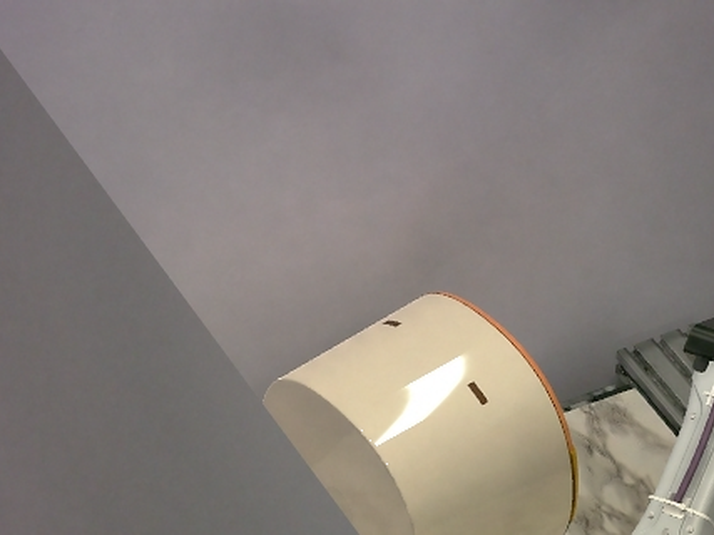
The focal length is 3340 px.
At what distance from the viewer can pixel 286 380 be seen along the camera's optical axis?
2.85 meters

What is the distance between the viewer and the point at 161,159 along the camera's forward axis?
2816mm

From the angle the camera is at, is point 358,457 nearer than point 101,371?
No

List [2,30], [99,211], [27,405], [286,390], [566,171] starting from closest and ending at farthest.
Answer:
[99,211] < [27,405] < [2,30] < [286,390] < [566,171]

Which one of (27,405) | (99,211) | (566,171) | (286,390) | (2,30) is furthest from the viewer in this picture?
(566,171)

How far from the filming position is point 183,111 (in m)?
2.80

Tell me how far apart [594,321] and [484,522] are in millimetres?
418

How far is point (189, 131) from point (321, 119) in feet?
0.42

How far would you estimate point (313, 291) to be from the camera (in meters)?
2.99

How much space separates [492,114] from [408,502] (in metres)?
0.39

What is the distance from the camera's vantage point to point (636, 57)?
3007mm

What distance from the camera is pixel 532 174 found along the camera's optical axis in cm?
303.4

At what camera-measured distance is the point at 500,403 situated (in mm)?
2823

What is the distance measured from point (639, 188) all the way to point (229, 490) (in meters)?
1.27

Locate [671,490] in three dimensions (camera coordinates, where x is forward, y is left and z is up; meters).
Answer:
(2.605, -0.245, -0.174)

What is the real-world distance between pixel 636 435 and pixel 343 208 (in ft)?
1.29

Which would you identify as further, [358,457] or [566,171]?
[566,171]

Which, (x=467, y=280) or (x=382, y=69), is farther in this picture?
(x=467, y=280)

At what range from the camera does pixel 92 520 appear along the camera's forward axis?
219.2 centimetres

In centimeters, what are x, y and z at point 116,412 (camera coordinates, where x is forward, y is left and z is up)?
(206.4, 14.9, -8.9)

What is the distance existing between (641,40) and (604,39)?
0.04 meters

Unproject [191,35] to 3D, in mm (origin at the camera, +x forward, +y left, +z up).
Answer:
(2753, 136, 191)

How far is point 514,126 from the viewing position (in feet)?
9.80
